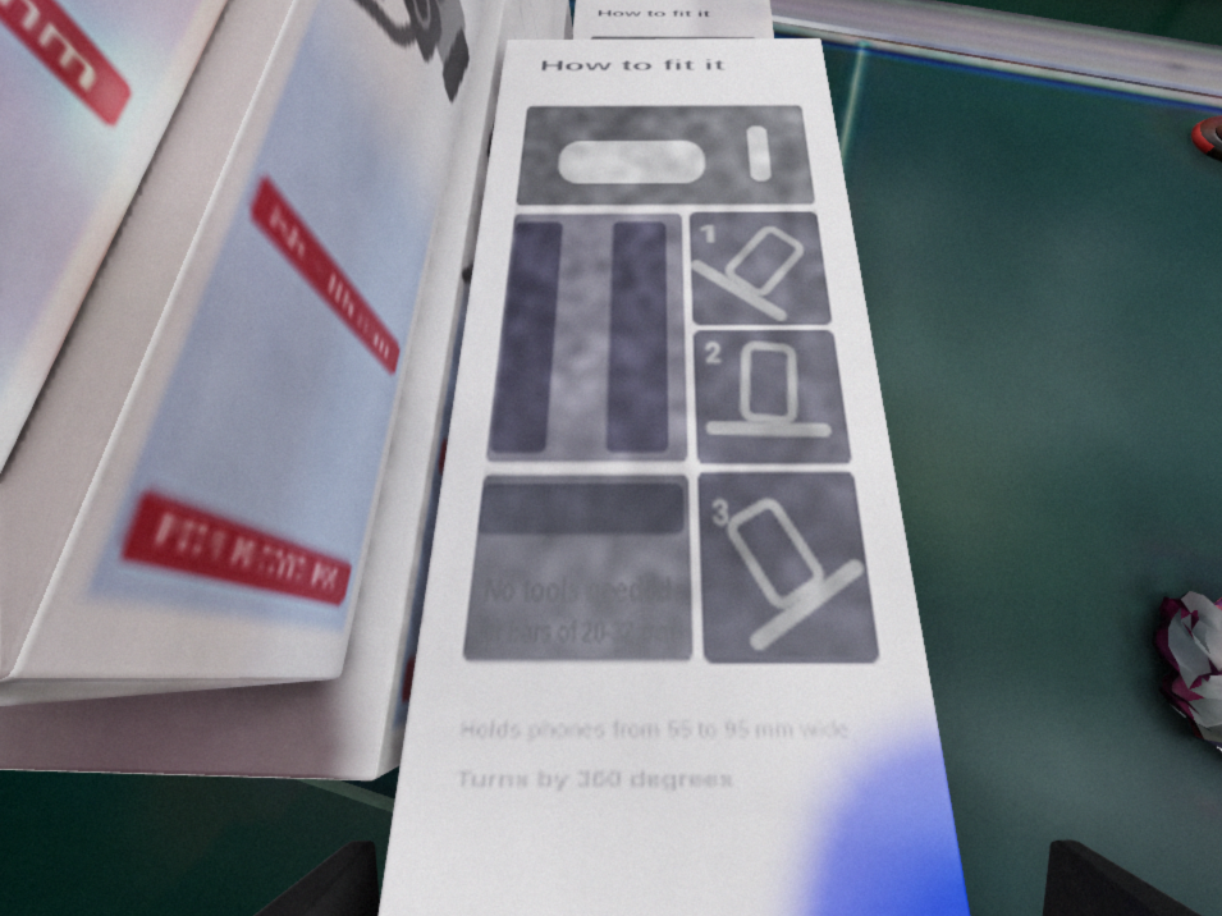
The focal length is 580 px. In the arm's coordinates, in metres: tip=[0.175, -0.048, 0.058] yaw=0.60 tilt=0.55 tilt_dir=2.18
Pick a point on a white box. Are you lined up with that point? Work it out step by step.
White box: at (626, 362)
Where the gripper would land: (698, 821)
Offset right in the picture ≈ -0.012 m
Offset up in the picture ≈ 0.068 m
Picture right, in the arm's axes = (cos(yaw), sin(yaw)) = (cos(0.60), sin(0.60)) = (0.825, 0.565)
Picture up, in the arm's axes = (-sin(yaw), cos(yaw)) = (-0.565, 0.825)
Move = offset right × picture right + offset up × picture up = -0.012 × (0.825, 0.565) + 0.068 × (-0.565, 0.825) = (-0.048, 0.049) m
Goal = tip + move = (0.175, -0.048) + (-0.048, 0.049) = (0.127, 0.001) m
Distance to move = √((-0.048)² + 0.049²) = 0.069 m
Lined up (within 0.02 m)? 0.069 ≥ 0.02, so no
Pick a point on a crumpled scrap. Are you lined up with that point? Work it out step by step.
Crumpled scrap: at (1212, 651)
Where the gripper would land: (698, 821)
Offset right in the picture ≈ 0.126 m
Offset up in the picture ≈ 0.027 m
Picture right, in the arm's axes = (cos(yaw), sin(yaw)) = (cos(0.60), sin(0.60)) = (0.825, 0.565)
Picture up, in the arm's axes = (-sin(yaw), cos(yaw)) = (-0.565, 0.825)
Move = offset right × picture right + offset up × picture up = 0.126 × (0.825, 0.565) + 0.027 × (-0.565, 0.825) = (0.089, 0.093) m
Goal = tip + move = (0.175, -0.048) + (0.089, 0.093) = (0.264, 0.045) m
Distance to move = √(0.089² + 0.093²) = 0.129 m
Lined up (within 0.02 m)? 0.129 ≥ 0.02, so no
